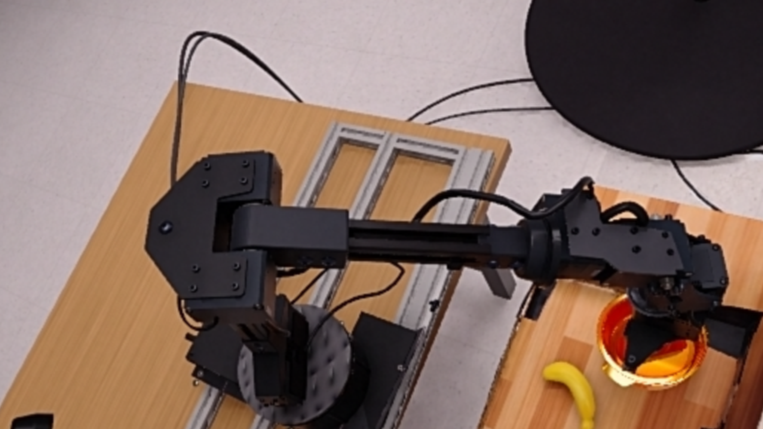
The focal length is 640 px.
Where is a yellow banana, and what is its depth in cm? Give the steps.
Location: (585, 405)
Edges: (555, 363), (592, 417)
Apparent size = sqrt((592 - 555)^2 + (417 - 363)^2) = 65 px
Physical size ≈ 5.9 cm
Depth = focal length * physical size / apparent size = 640 * 5.9 / 65 = 58.1 cm
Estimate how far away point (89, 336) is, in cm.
91.8
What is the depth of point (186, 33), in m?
1.907
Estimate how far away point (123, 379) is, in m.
0.867
